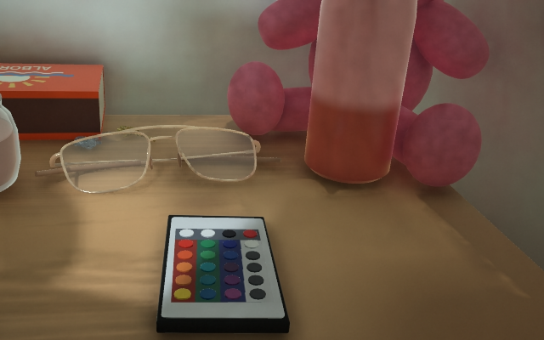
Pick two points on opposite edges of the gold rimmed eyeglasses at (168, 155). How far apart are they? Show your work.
Actual size ~ 14.1 cm
Edge pixels: (50, 166), (260, 147)
Apparent size = sqrt((260 - 50)**2 + (166 - 147)**2) = 211 px
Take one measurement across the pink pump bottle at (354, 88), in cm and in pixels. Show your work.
Actual size ~ 6.0 cm
Edge pixels: (311, 84), (402, 93)
Apparent size = sqrt((402 - 311)**2 + (93 - 84)**2) = 91 px
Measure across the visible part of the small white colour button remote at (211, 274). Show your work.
Actual size ~ 5.5 cm
Edge pixels: (161, 274), (277, 274)
Apparent size = 277 - 161 = 116 px
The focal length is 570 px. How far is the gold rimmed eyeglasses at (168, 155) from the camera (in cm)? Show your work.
Depth = focal length * actual size / apparent size = 570 * 14.1 / 211 = 38.1 cm
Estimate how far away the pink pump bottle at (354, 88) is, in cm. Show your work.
Depth = focal length * actual size / apparent size = 570 * 6.0 / 91 = 37.6 cm
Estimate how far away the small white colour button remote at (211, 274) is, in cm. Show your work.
Depth = focal length * actual size / apparent size = 570 * 5.5 / 116 = 27.0 cm
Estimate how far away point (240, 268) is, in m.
0.28
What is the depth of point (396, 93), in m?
0.37
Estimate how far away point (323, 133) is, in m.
0.38
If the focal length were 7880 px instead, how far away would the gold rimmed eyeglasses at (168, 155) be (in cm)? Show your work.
Depth = focal length * actual size / apparent size = 7880 * 14.1 / 211 = 526.6 cm
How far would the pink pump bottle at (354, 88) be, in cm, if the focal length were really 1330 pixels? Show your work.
Depth = focal length * actual size / apparent size = 1330 * 6.0 / 91 = 87.7 cm
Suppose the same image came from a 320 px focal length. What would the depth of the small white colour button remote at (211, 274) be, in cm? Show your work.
Depth = focal length * actual size / apparent size = 320 * 5.5 / 116 = 15.2 cm
